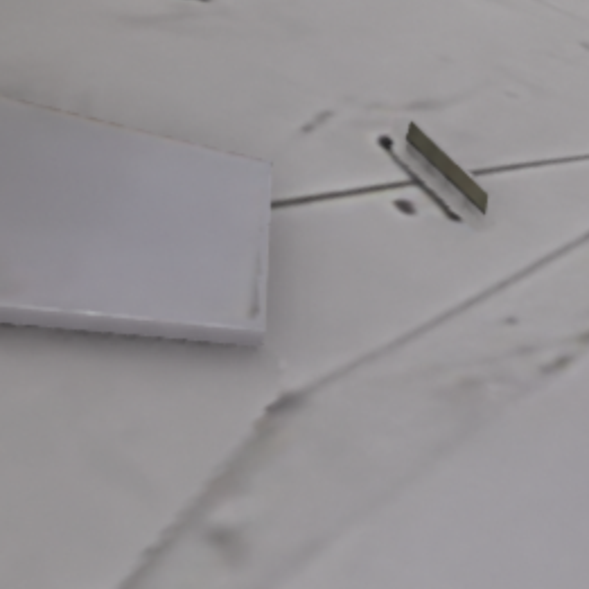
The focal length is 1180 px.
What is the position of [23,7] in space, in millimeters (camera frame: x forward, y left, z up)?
(192, 43, 46)

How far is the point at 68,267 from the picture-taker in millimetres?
142

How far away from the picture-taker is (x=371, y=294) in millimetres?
156

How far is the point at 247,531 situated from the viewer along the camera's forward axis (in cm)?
12.3

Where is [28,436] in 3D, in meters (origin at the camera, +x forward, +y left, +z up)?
(0.127, 0.027, -0.014)

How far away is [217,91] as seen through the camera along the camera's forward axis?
18.5 cm

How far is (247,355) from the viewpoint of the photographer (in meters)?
0.142

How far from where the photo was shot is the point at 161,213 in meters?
0.153

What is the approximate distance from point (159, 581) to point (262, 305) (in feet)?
0.125

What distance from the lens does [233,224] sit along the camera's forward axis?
0.506 feet

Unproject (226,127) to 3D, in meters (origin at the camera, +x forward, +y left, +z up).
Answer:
(0.178, 0.010, 0.025)

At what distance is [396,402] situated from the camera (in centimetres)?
14.1

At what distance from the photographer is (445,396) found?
5.66 inches
